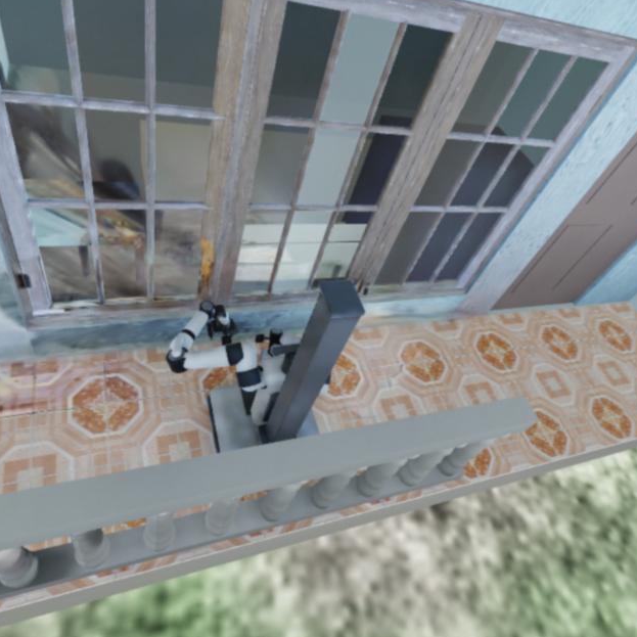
Query: In this image, which is closer: the point at (90, 322) or the point at (513, 272)?
Result: the point at (90, 322)
Query: In this image, which is closer: the point at (209, 207) or the point at (143, 106)?
Result: the point at (143, 106)
Query: In this image, which is closer: the point at (228, 430) or the point at (85, 182)?
Result: the point at (85, 182)
Query: Find the real distance, not the image one, between the point at (228, 430) and the point at (513, 272). (in m)
Result: 2.06 meters
